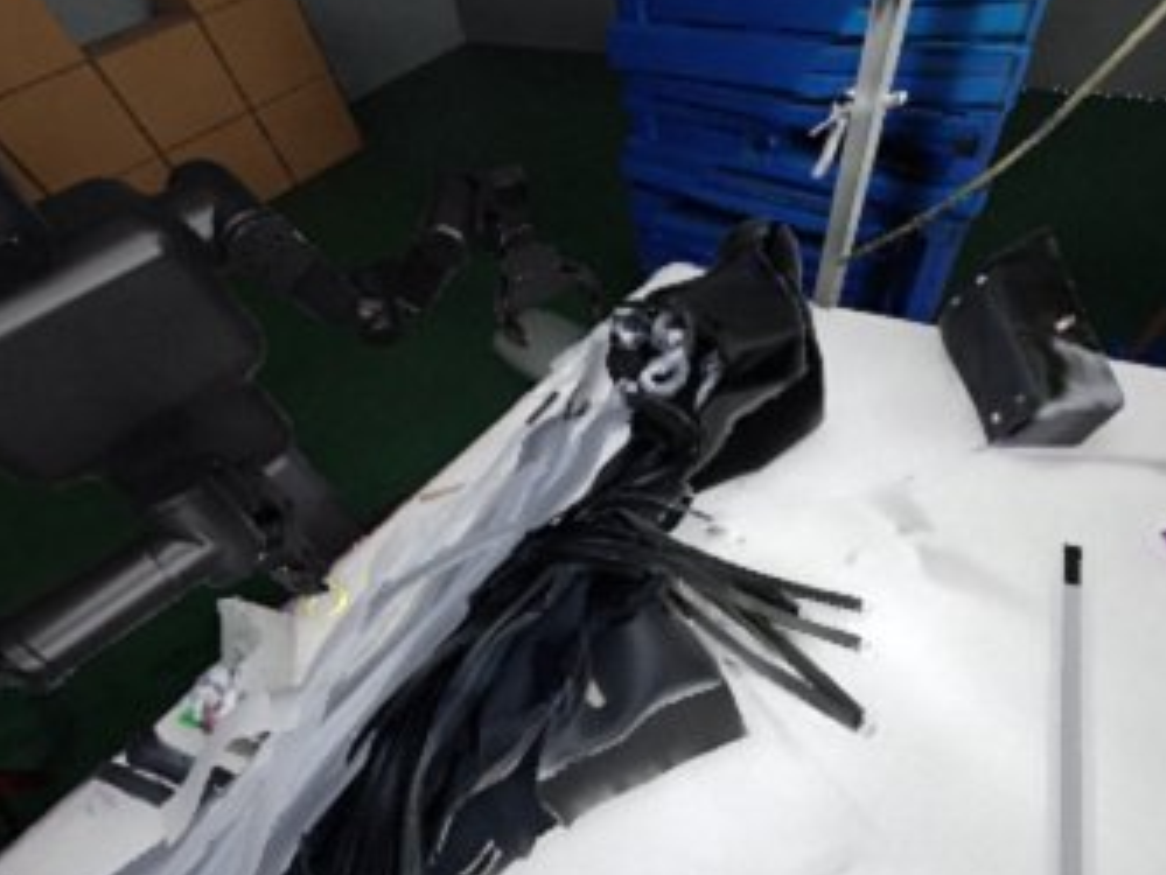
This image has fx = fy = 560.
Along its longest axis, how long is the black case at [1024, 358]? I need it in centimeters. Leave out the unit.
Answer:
30.9
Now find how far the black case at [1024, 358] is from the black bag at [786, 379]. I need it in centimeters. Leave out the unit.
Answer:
32.0
